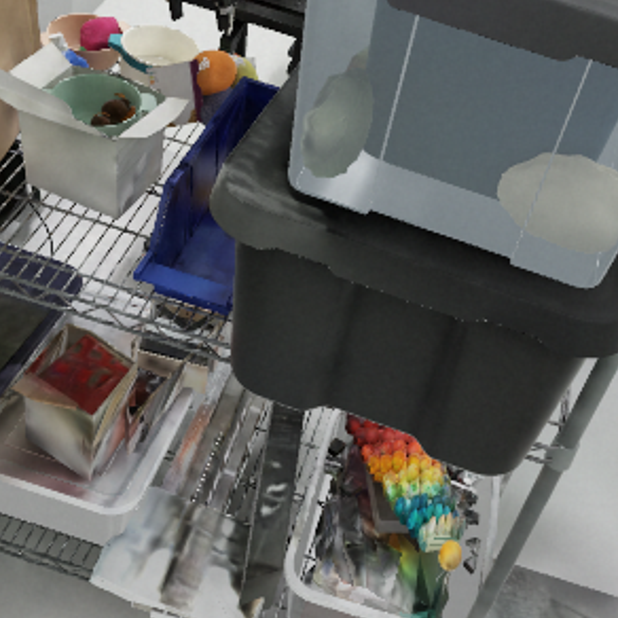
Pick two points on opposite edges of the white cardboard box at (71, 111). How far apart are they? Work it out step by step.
True span ≈ 17.7 cm
Edge pixels: (40, 188), (90, 68)
Apparent span = √((90 - 40)² + (188 - 68)²) = 130 px
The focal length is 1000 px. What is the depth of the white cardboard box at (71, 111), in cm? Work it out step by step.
Depth = focal length × true span / apparent span = 1000 × 17.7 / 130 = 136.2 cm
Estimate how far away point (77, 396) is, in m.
1.46
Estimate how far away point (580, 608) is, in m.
1.87
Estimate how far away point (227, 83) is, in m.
1.51
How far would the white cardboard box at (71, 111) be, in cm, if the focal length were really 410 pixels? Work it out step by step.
Depth = focal length × true span / apparent span = 410 × 17.7 / 130 = 55.8 cm
